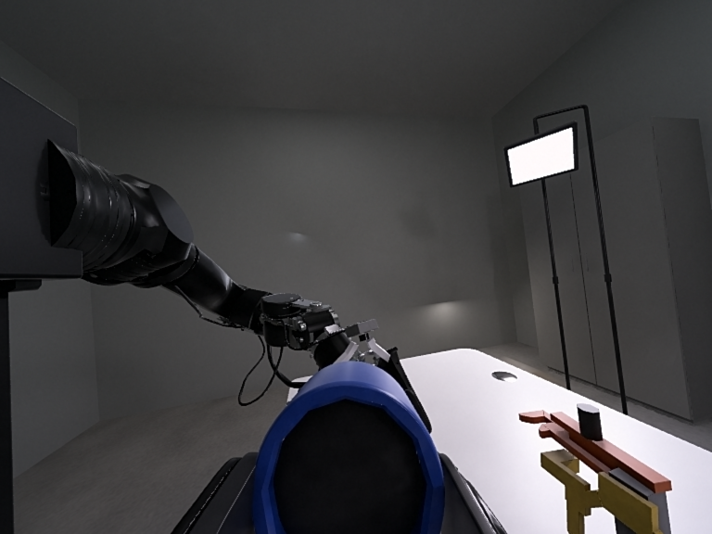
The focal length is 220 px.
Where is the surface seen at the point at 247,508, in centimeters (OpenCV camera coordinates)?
(-3.2, 7.1, 6.6)

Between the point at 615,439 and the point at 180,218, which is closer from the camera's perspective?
the point at 180,218

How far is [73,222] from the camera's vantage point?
0.467ft

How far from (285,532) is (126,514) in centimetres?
197.6

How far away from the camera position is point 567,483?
20.8cm

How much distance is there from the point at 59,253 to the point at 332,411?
0.657 ft

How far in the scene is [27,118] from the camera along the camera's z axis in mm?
131

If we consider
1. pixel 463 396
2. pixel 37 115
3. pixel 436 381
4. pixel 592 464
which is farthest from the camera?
pixel 436 381

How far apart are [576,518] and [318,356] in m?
0.29

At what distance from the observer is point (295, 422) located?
7.5cm

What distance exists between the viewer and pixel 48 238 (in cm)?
13.7

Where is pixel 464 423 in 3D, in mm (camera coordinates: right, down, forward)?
(255, 366, 524)

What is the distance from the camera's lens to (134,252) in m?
0.21

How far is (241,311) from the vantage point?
1.363 ft

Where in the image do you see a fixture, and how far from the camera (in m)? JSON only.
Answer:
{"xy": [634, 497], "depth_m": 0.167}

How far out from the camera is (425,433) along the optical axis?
0.07 m

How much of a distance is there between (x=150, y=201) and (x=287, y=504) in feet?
0.88
